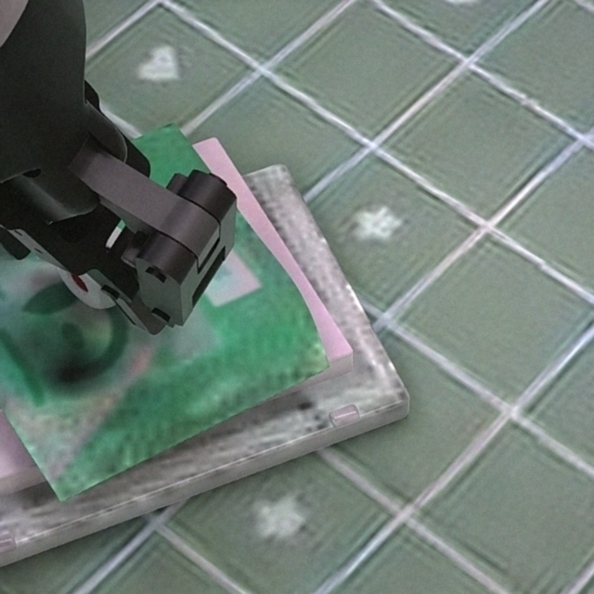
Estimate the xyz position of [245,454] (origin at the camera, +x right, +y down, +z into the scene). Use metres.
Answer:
(-0.015, 0.045, 0.563)

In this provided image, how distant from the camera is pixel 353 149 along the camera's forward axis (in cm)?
64.1

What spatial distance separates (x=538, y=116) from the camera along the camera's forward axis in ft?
2.123

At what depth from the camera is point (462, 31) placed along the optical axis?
0.671 metres

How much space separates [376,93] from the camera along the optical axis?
2.149 ft

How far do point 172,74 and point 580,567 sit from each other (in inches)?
8.78

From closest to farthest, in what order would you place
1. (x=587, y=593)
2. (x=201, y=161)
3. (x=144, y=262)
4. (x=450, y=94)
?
(x=144, y=262) → (x=587, y=593) → (x=201, y=161) → (x=450, y=94)

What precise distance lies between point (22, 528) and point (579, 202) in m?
0.205

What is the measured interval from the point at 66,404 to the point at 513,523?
13.0 centimetres

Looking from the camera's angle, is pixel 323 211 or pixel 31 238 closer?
pixel 31 238

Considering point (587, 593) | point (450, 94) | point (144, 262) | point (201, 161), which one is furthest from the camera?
point (450, 94)

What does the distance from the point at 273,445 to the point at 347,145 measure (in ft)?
0.401

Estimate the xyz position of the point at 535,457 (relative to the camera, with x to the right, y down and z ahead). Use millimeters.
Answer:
(69, 46, 570)

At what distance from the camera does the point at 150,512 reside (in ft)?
1.846

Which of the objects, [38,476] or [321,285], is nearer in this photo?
[38,476]

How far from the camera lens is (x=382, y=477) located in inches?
22.34

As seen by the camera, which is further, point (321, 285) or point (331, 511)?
point (321, 285)

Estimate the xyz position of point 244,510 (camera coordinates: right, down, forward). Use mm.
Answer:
(-15, 61, 562)

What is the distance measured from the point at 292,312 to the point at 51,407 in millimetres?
73

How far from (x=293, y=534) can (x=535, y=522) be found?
68mm

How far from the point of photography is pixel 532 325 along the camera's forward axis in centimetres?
59.8

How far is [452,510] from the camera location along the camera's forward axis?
56.0 centimetres

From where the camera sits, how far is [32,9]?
398mm
